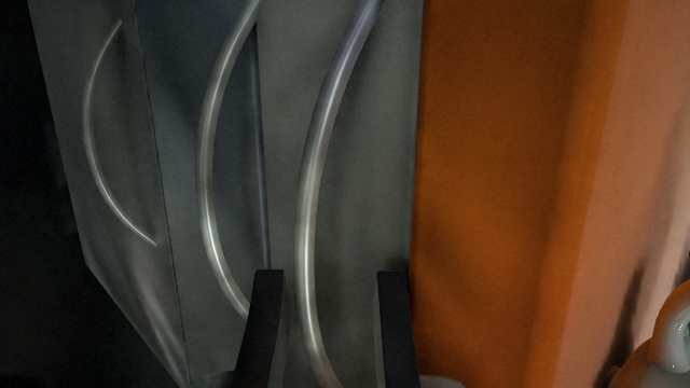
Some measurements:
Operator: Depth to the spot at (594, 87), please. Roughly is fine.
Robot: Around 0.07 m.
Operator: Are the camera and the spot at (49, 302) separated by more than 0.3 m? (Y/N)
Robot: Y.
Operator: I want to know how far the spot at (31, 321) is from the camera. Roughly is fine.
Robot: Somewhere near 0.52 m.
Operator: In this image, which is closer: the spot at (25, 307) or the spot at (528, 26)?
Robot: It's the spot at (528, 26).
